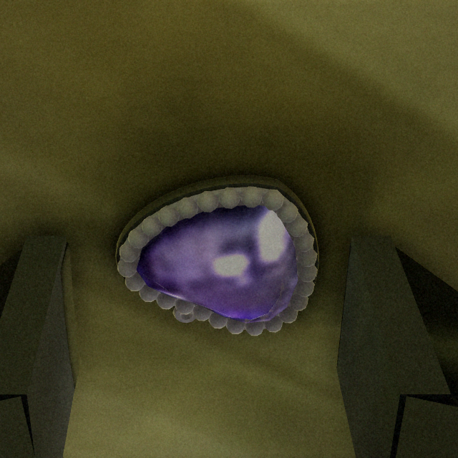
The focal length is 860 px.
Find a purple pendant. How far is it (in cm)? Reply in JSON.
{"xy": [255, 235], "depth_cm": 13.2}
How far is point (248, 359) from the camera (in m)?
0.160
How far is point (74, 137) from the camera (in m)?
0.128
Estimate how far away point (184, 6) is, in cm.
11.5
